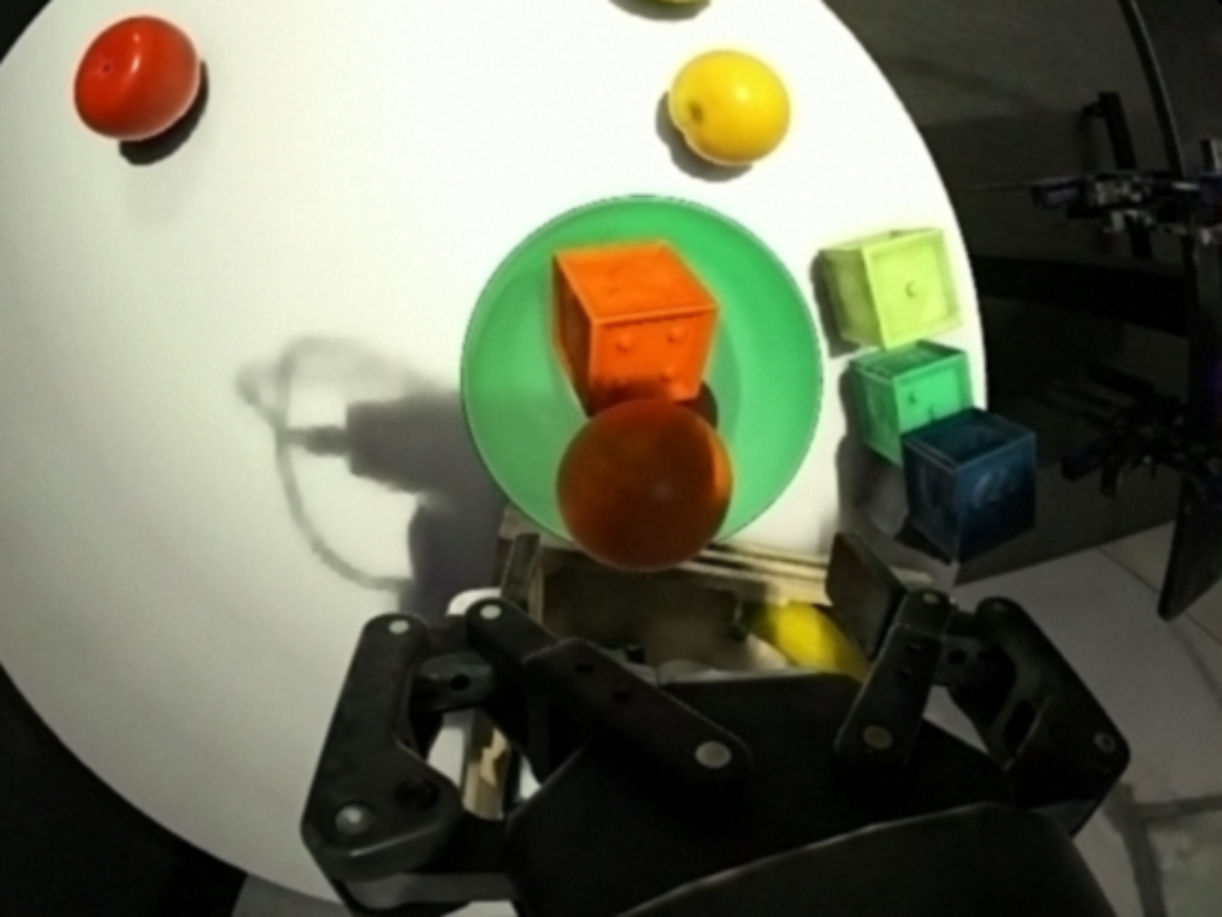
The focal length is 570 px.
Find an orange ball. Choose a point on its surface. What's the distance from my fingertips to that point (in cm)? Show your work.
Where the fingertips would meet: pixel (684, 539), depth ≈ 17.1 cm
Orange ball: pixel (619, 505), depth ≈ 20.1 cm
Forward = object depth - fingertip depth = 20.1 - 17.1 = 3.0 cm
Right of the fingertips ≈ -1.7 cm
Down from the fingertips ≈ -1.1 cm
Straight-line distance = √(forward² + right² + down²) = √(3.0² + (-1.7)² + (-1.1)²) = 3.6 cm
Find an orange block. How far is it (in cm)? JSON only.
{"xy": [659, 312], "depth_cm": 20.4}
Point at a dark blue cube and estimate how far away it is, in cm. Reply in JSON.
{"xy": [951, 479], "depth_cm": 22.4}
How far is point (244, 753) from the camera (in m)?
0.431
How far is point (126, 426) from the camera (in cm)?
30.8
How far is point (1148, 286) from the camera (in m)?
0.313
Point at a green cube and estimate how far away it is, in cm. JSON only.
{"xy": [887, 391], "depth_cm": 26.7}
